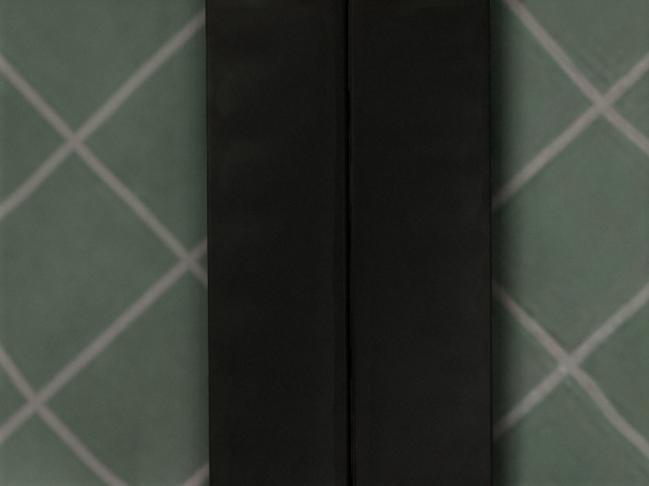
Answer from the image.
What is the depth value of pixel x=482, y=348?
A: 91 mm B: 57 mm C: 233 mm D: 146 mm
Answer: D
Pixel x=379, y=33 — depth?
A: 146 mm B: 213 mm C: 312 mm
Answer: A
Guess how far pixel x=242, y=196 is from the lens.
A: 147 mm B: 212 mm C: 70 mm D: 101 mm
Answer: A
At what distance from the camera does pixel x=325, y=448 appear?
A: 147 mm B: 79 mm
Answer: A
